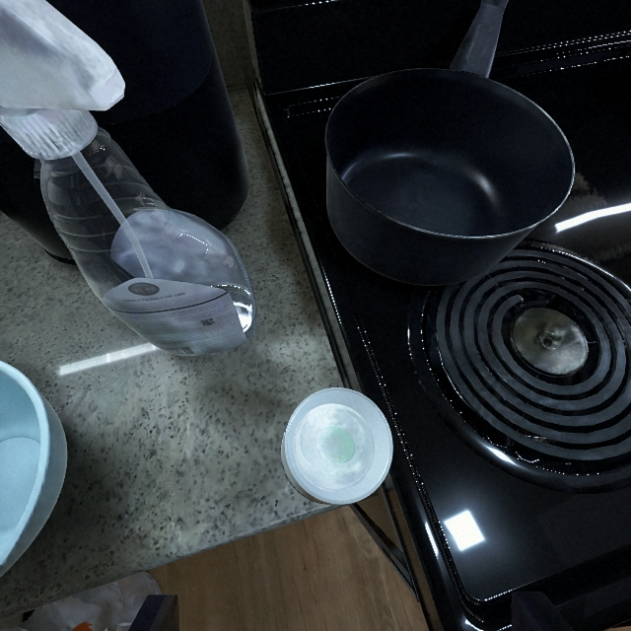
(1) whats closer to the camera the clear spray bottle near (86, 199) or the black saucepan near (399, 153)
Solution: the clear spray bottle
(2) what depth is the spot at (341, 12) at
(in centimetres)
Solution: approx. 35.5 cm
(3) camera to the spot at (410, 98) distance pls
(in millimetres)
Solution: approx. 306 mm
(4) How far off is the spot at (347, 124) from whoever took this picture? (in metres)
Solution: approx. 0.294 m
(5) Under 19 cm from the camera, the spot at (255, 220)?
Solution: no
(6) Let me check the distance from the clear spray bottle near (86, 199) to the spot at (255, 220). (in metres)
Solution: approx. 0.260 m
